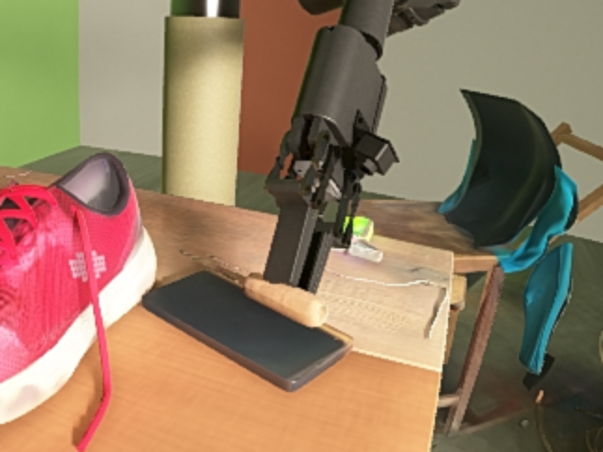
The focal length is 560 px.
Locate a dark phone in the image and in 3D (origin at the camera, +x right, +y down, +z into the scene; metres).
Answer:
(269, 331), at (-0.023, 0.077, 0.403)

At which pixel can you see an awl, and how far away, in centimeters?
(307,305), 37.8 centimeters

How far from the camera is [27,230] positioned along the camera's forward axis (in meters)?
0.32

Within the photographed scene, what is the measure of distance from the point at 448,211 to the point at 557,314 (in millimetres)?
372

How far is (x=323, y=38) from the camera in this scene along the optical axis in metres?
0.44

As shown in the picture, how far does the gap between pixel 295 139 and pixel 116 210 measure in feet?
0.47

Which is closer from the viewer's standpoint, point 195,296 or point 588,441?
point 195,296

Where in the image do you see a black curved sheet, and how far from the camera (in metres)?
[527,167], 1.239 metres

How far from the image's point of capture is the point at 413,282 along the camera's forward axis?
528 millimetres

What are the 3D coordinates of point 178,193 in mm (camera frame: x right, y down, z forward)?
(-244, -66, 1093)

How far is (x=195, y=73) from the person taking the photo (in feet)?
3.30

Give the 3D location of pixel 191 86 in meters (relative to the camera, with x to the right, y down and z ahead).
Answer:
(-0.201, -0.263, 1.014)

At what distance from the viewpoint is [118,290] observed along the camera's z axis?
1.316ft

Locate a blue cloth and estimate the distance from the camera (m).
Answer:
(536,333), 1.235 m

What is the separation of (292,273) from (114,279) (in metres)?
0.13

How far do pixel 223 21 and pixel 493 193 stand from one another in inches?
30.58

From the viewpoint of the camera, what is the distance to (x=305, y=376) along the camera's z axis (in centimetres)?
35.7

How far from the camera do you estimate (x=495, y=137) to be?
1323mm

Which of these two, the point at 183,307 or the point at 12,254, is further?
the point at 183,307

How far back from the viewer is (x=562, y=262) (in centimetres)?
114.2

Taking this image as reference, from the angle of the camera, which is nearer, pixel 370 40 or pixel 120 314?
pixel 120 314
